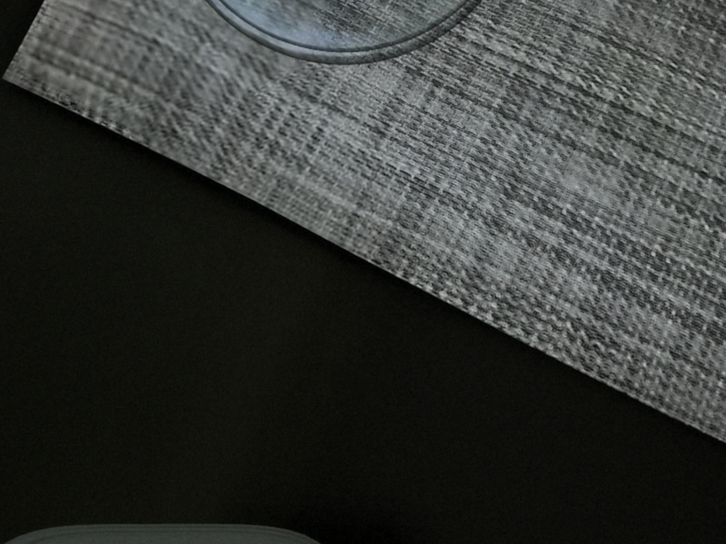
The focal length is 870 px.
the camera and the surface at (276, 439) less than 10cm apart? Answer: no
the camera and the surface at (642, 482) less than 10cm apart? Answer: no
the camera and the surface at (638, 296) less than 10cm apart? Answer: no
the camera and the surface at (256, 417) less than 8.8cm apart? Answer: no
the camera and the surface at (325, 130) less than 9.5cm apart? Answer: no
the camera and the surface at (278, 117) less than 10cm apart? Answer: no
